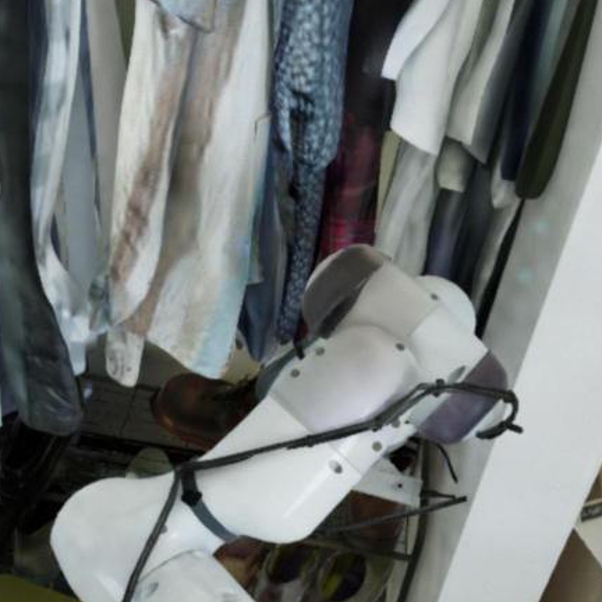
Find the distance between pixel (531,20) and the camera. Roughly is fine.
115 centimetres.
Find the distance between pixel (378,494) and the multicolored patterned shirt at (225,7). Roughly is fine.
69 centimetres.
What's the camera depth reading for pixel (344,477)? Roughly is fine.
92 centimetres.
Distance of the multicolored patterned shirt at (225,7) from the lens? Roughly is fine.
117 centimetres.
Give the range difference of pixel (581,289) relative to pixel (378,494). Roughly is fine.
-36 centimetres.
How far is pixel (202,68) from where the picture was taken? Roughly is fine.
121 centimetres.
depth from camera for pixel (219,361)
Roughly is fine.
140 centimetres.
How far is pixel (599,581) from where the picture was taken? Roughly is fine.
164 centimetres.
